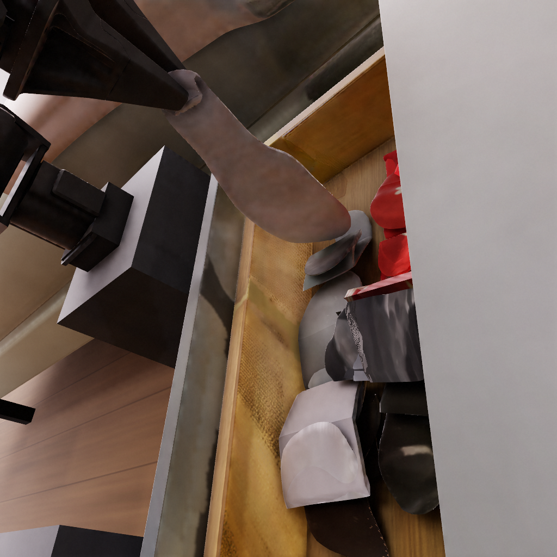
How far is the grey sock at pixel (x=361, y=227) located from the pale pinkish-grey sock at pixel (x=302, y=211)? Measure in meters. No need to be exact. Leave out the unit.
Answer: 0.07
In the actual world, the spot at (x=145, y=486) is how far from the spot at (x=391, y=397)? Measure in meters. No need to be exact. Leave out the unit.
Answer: 0.89
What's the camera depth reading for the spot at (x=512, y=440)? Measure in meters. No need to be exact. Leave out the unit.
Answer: 0.12
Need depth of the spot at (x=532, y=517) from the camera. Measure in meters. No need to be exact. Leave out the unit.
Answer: 0.11
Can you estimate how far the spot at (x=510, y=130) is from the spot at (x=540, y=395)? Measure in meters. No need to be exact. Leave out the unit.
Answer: 0.09
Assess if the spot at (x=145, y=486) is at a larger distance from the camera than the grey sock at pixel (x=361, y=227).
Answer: Yes.
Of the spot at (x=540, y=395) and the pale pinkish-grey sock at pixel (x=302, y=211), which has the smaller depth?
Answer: spot at (x=540, y=395)
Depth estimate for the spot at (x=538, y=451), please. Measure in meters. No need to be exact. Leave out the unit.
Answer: 0.11
